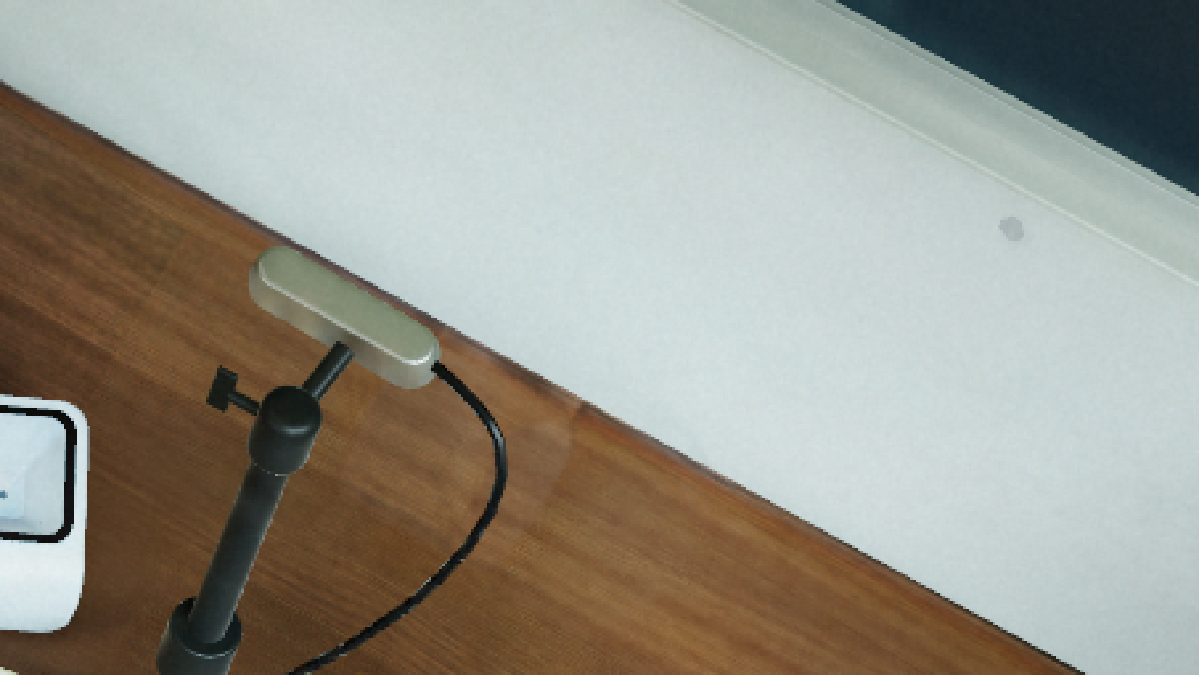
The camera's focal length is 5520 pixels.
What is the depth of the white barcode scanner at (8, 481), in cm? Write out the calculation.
Physical size ~ 13.8 cm
Edge pixels: (2, 629), (13, 397)
Apparent size = sqrt((13 - 2)**2 + (629 - 397)**2) = 232 px
Distance from the camera = focal length * physical size / apparent size = 5520 * 13.8 / 232 = 328.3 cm
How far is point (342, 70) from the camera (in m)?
3.371
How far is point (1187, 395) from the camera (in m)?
3.246
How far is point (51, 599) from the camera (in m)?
3.271
